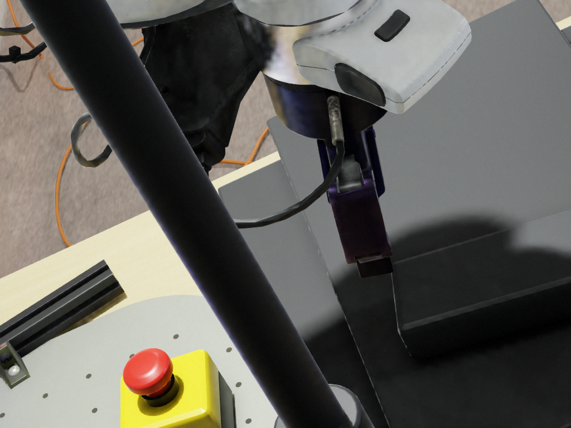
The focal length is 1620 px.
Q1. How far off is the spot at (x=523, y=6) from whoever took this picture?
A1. Roughly 126 centimeters

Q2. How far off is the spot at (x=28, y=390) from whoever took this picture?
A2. Roughly 136 centimeters

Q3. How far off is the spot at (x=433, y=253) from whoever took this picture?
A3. Roughly 107 centimeters

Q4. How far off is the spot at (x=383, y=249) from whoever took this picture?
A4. Roughly 95 centimeters

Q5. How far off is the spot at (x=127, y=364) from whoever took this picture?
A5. Roughly 121 centimeters

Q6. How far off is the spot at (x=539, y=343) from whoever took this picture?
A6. Roughly 102 centimeters

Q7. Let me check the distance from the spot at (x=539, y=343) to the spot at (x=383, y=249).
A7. Roughly 14 centimeters

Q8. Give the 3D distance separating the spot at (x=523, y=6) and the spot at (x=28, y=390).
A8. Roughly 52 centimeters

